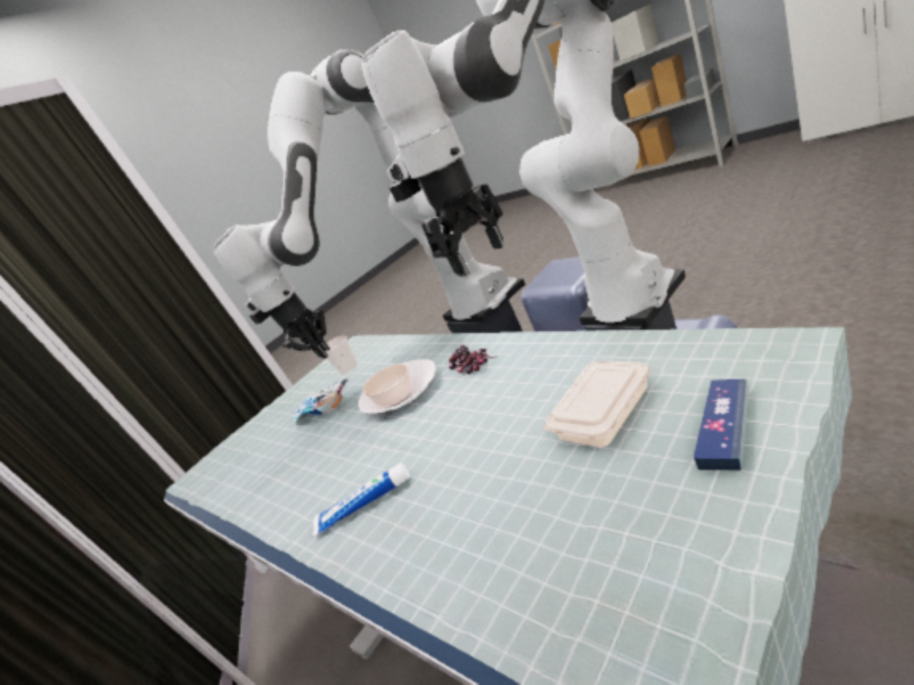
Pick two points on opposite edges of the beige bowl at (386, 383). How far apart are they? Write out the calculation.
True span ≈ 10.4 cm
Edge pixels: (368, 396), (410, 375)
Apparent span = √((410 − 368)² + (396 − 375)²) = 47 px
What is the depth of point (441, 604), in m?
0.69
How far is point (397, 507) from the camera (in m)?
0.90
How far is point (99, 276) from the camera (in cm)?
169.1
